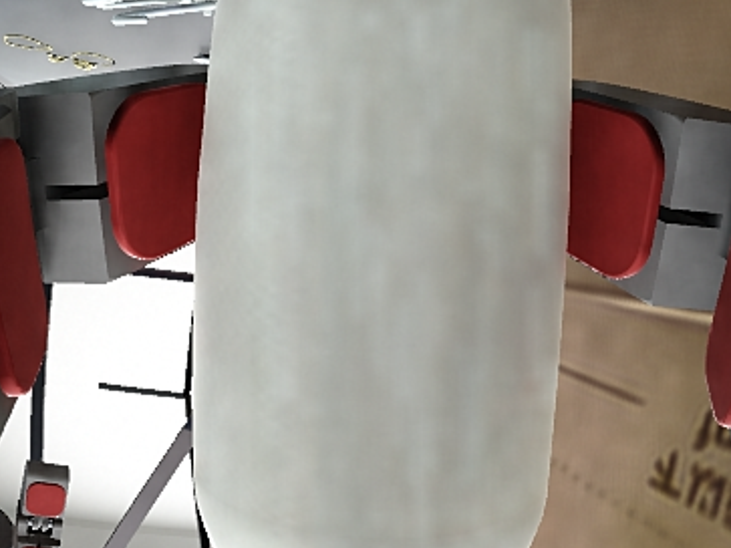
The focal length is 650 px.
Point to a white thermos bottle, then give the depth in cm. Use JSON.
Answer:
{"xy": [395, 367], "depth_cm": 8.5}

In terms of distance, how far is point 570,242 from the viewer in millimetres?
123

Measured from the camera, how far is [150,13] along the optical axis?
22.7 cm

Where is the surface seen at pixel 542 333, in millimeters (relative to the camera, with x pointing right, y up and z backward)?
(27, -9, -96)

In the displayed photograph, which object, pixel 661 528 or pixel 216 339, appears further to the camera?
pixel 661 528

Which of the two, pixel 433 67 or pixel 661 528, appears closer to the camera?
pixel 433 67

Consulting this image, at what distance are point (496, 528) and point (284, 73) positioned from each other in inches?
2.90

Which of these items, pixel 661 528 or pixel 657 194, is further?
pixel 661 528

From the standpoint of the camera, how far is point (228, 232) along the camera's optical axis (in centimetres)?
9.3

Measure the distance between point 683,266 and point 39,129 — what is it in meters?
0.113

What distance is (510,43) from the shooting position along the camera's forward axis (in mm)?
87

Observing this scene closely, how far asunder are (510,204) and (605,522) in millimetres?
126

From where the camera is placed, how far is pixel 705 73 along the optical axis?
151mm

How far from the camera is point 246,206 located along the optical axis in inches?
3.56

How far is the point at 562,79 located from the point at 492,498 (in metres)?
0.066

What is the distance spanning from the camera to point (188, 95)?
0.114 meters

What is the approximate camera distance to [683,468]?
14.5 cm

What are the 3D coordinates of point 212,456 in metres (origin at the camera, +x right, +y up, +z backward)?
(-0.024, -0.029, -0.098)
